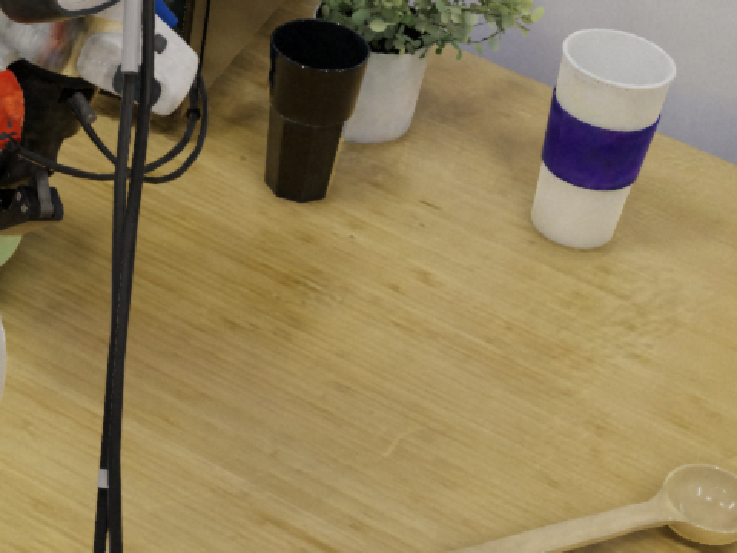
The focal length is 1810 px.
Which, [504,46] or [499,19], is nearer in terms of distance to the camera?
[499,19]

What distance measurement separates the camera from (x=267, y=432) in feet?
4.004

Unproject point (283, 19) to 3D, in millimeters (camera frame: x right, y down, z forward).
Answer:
(-79, -237, 1666)

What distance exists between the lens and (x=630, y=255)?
1.454 metres

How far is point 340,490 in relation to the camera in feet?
3.895

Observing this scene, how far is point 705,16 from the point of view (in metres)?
1.607

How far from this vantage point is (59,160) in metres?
1.432

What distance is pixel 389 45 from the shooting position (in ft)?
4.819

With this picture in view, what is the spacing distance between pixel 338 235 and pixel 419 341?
0.134 meters

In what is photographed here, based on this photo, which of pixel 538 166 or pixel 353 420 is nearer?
pixel 353 420

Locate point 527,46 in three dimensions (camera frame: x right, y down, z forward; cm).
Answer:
(15.0, -21.6, 170.0)

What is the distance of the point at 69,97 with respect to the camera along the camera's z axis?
1141 millimetres

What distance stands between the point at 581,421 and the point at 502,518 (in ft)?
0.406

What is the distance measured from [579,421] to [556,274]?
0.173 metres

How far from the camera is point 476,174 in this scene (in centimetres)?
151.3

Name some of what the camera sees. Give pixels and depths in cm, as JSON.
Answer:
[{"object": "white cup", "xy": [604, 139], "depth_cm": 137.4}, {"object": "black cup", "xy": [301, 60], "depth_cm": 142.5}, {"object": "beige spoon", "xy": [707, 509], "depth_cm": 122.5}]

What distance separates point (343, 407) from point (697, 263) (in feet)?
1.205
